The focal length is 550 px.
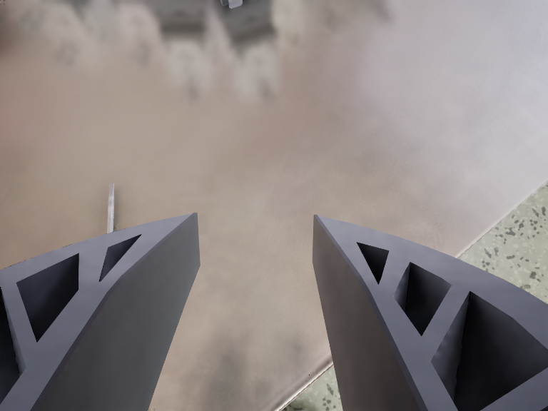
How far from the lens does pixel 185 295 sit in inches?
3.96

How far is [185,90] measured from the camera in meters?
0.235

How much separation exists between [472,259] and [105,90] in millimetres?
1045

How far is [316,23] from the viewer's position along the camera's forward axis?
246 mm

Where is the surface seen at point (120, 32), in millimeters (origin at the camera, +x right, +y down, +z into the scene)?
(-67, -76, 243)

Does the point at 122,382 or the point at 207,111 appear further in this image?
the point at 207,111

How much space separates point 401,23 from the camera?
0.246 m

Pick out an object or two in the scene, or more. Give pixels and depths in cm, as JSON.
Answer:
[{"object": "silver screwdriver", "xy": [110, 229], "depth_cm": 21.2}]

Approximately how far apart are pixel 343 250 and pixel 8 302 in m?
0.045

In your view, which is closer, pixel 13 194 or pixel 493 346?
pixel 493 346

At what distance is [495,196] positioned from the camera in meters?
0.222

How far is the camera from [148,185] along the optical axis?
22.1 centimetres

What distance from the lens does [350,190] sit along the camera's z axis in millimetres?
222

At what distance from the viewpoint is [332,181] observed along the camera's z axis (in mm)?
223

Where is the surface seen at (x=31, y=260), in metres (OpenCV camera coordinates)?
(-0.034, 0.008, 0.077)

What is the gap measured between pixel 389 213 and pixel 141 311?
156mm

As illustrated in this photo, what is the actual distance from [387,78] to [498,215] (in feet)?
0.240
